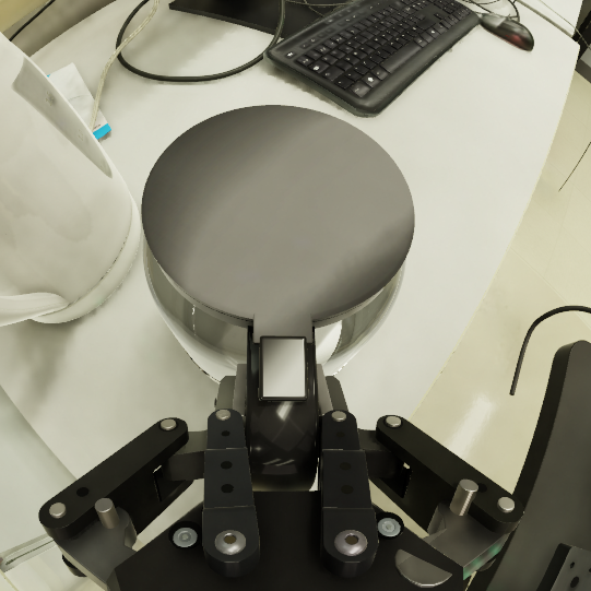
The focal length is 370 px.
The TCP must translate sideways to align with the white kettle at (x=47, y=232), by 15cm to the left.
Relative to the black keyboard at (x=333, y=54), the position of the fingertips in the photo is lower.
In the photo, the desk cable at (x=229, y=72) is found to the left of the gripper.
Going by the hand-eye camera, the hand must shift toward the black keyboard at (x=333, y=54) up.
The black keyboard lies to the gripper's right.
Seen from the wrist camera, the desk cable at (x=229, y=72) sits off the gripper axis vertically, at 24cm up.
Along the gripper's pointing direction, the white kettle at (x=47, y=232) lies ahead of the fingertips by 6cm.
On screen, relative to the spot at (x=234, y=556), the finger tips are higher.
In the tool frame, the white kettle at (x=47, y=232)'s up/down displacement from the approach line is 7cm up.
